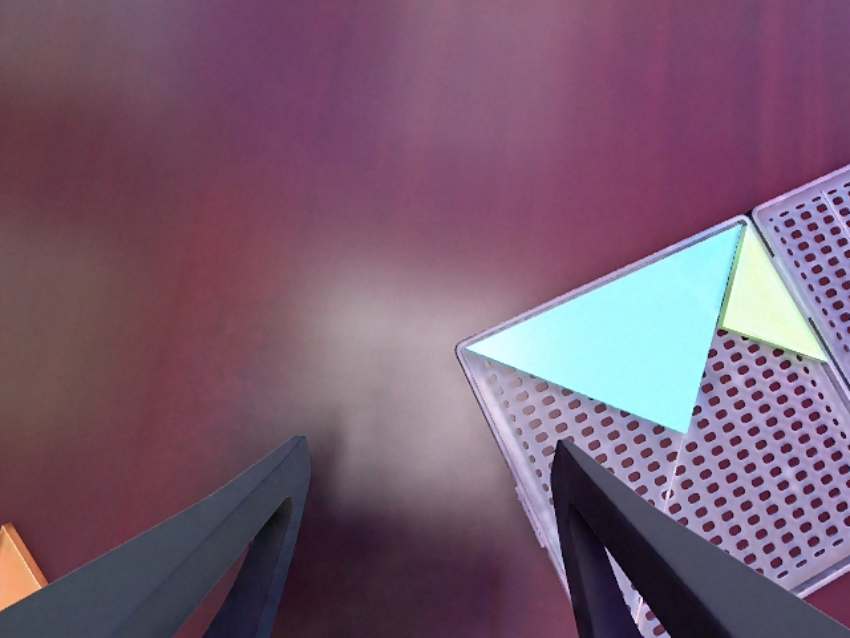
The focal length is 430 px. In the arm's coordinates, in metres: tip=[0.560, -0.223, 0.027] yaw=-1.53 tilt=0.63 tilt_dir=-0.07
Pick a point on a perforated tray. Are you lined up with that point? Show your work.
Perforated tray: pixel (834, 379)
Going straight down, the gripper lands at: (418, 431)
Gap right in the picture ≈ 0.178 m
Gap up in the picture ≈ 0.027 m
Picture right, in the arm's axes = (cos(yaw), sin(yaw)) = (cos(-1.53), sin(-1.53)) = (0.041, -0.999)
Picture up, in the arm's axes = (-sin(yaw), cos(yaw)) = (0.999, 0.041)
Move = gap right × picture right + gap up × picture up = 0.178 × (0.041, -0.999) + 0.027 × (0.999, 0.041) = (0.034, -0.177) m
Target = tip + move = (0.560, -0.223) + (0.034, -0.177) = (0.594, -0.400) m
Length of the move = √(0.034² + (-0.177)²) = 0.180 m
Lined up (within 0.02 m)? 0.180 ≥ 0.02, so no
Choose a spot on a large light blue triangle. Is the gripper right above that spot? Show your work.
Large light blue triangle: pixel (611, 355)
Going straight down, the gripper lands at: (418, 431)
Gap right in the picture ≈ 0.079 m
Gap up in the picture ≈ 0.034 m
Picture right, in the arm's axes = (cos(yaw), sin(yaw)) = (cos(-1.53), sin(-1.53)) = (0.041, -0.999)
Picture up, in the arm's axes = (-sin(yaw), cos(yaw)) = (0.999, 0.041)
Move = gap right × picture right + gap up × picture up = 0.079 × (0.041, -0.999) + 0.034 × (0.999, 0.041) = (0.037, -0.078) m
Target = tip + move = (0.560, -0.223) + (0.037, -0.078) = (0.597, -0.301) m
Length of the move = √(0.037² + (-0.078)²) = 0.086 m
Lined up (within 0.02 m)? 0.086 ≥ 0.02, so no
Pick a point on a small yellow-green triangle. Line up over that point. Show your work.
Small yellow-green triangle: pixel (751, 303)
Going straight down, the gripper lands at: (418, 431)
Gap right in the picture ≈ 0.142 m
Gap up in the picture ≈ 0.058 m
Picture right, in the arm's axes = (cos(yaw), sin(yaw)) = (cos(-1.53), sin(-1.53)) = (0.041, -0.999)
Picture up, in the arm's axes = (-sin(yaw), cos(yaw)) = (0.999, 0.041)
Move = gap right × picture right + gap up × picture up = 0.142 × (0.041, -0.999) + 0.058 × (0.999, 0.041) = (0.064, -0.139) m
Target = tip + move = (0.560, -0.223) + (0.064, -0.139) = (0.624, -0.362) m
Length of the move = √(0.064² + (-0.139)²) = 0.153 m
Already lined up (within 0.02 m)? 0.153 ≥ 0.02, so no
